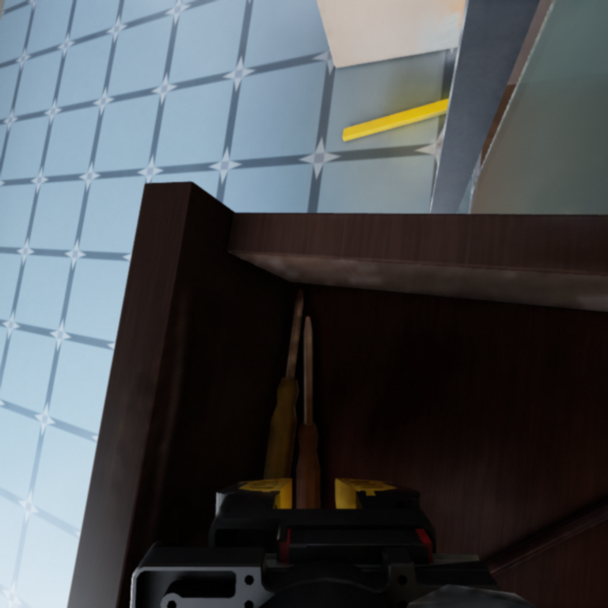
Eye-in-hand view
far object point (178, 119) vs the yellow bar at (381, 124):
Point (178, 119)
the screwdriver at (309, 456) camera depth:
187 mm
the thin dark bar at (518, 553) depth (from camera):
153 mm
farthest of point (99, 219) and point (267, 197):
Point (99, 219)
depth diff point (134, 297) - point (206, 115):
-1325 mm
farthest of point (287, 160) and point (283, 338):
Point (287, 160)
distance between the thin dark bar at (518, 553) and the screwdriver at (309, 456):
118 mm
